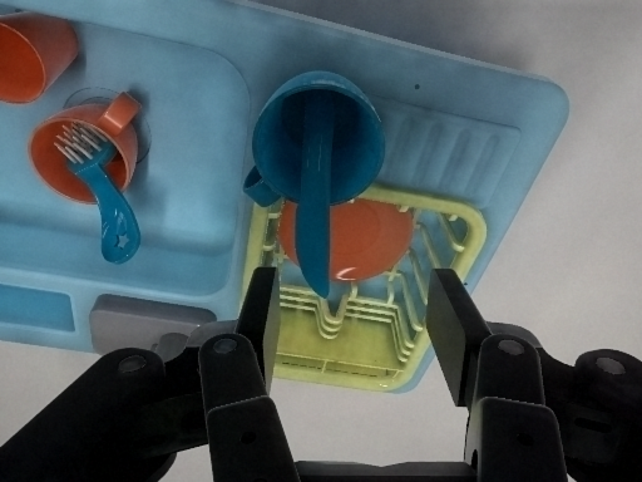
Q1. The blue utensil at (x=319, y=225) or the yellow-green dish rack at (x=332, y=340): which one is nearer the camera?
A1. blue utensil

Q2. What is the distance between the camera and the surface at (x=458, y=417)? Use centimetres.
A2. 57.9

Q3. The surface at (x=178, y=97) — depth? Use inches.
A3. 11.6

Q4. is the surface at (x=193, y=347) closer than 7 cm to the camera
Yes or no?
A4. no

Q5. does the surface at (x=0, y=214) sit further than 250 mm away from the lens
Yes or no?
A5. yes

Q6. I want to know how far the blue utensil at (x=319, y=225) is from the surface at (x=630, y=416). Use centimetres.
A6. 14.7

